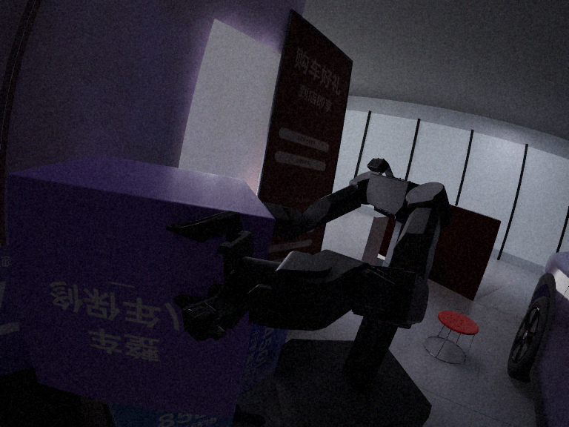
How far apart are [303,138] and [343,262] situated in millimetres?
1583

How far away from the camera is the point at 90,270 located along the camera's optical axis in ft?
1.108

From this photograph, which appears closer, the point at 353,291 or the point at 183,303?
the point at 353,291

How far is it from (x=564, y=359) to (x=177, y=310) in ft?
5.361

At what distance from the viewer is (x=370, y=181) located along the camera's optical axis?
1.063m

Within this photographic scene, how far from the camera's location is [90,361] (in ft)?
1.204

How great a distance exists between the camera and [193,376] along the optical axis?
0.417 m

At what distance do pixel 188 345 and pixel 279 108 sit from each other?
142.9 cm

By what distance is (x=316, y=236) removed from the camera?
87.23 inches

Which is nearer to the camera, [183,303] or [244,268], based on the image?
[244,268]

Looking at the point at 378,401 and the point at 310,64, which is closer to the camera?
the point at 378,401

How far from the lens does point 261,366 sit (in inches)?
50.71

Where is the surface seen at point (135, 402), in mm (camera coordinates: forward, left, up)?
(405, 273, -347)

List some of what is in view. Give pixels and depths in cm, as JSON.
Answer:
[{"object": "dark red banner stand", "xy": [323, 79], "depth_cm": 183.8}]

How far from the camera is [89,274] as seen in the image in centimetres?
33.8

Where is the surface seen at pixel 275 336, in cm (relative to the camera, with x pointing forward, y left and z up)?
(130.8, 4.1, -58.7)

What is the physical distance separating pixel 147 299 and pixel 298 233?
0.768 m

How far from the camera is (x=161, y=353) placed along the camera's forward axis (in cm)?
39.3
